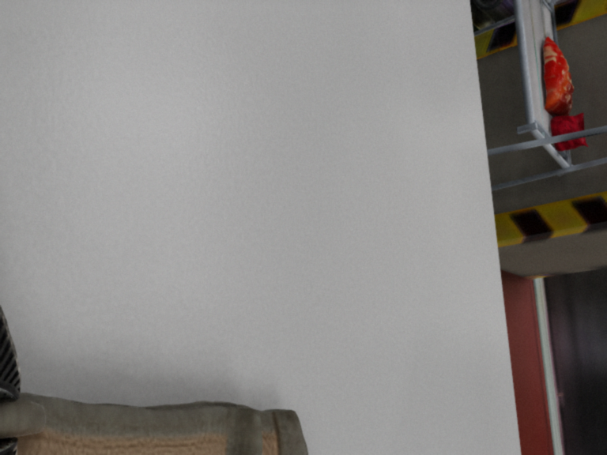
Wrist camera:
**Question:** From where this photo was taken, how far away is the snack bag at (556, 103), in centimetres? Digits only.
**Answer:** 191.5

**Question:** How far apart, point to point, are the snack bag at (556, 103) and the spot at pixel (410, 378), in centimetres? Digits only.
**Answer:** 164.9

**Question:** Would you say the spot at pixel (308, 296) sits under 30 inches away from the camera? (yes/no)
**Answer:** Yes

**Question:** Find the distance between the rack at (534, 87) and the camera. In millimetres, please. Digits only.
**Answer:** 1879

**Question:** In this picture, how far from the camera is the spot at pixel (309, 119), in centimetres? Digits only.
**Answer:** 41.1

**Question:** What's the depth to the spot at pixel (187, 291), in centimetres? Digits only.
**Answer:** 31.3

